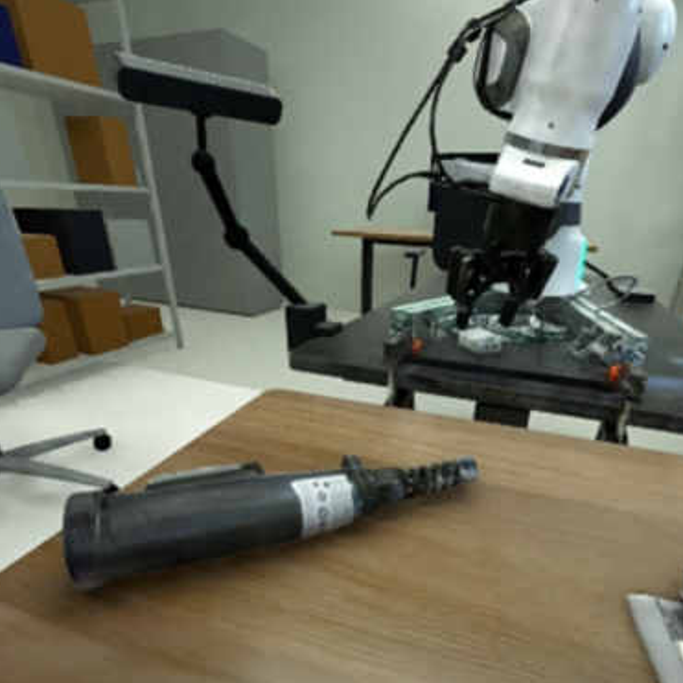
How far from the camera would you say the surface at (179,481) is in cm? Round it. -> 25 cm
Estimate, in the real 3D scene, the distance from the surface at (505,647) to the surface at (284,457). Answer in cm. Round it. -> 22 cm
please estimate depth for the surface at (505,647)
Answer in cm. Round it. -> 18 cm
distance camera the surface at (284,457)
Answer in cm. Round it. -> 35 cm
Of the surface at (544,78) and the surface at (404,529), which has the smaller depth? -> the surface at (404,529)
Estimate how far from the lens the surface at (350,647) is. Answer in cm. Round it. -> 18 cm
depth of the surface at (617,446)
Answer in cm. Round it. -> 35 cm
